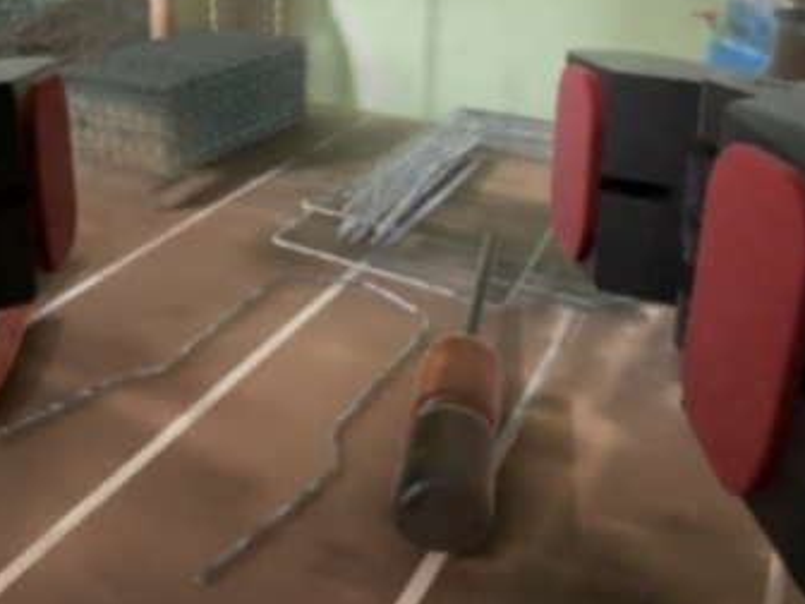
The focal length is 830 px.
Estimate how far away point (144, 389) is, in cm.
27.8
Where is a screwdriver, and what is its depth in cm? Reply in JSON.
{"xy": [463, 492], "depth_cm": 20.1}
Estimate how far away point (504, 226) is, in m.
0.399
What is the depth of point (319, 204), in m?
0.412
